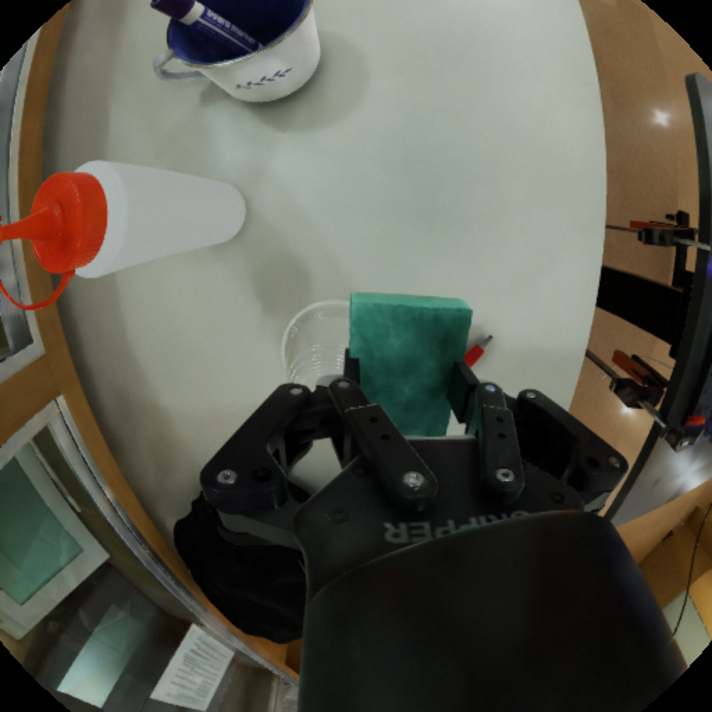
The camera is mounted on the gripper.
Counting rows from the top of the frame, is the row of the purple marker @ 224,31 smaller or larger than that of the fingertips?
Smaller.
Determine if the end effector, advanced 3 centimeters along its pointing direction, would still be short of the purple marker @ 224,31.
Yes.
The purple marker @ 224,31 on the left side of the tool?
Yes.
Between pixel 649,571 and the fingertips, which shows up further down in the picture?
Pixel 649,571.
